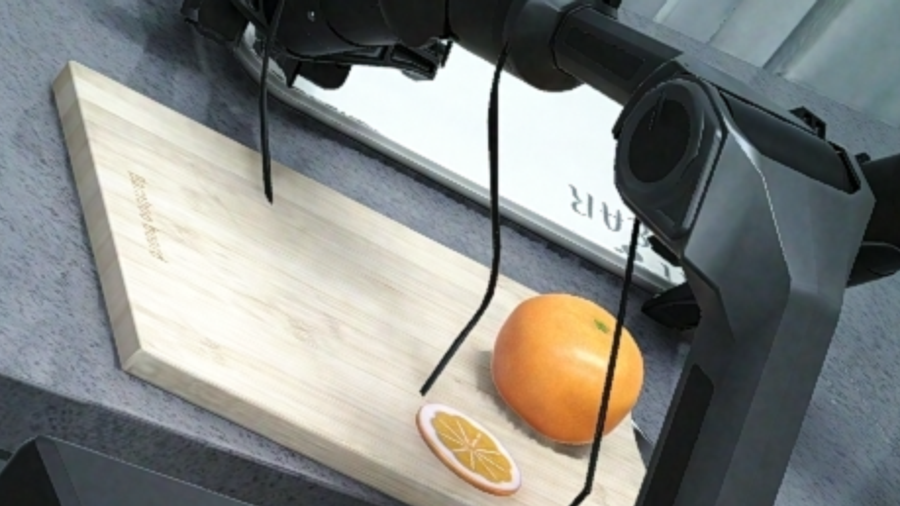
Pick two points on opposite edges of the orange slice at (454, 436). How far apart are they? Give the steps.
True span ≈ 5.9 cm
Endpoints: (423, 405), (512, 493)
Apparent span = √((512 − 423)² + (493 − 405)²) = 125 px
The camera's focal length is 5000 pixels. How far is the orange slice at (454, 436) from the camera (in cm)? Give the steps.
Distance from the camera = focal length × true span ÷ apparent span = 5000 × 5.9 ÷ 125 = 236.0 cm
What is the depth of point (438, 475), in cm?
225.4
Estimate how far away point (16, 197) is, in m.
2.246
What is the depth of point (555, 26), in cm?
223.3
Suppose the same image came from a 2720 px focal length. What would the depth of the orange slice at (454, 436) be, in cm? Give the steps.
Distance from the camera = focal length × true span ÷ apparent span = 2720 × 5.9 ÷ 125 = 128.4 cm
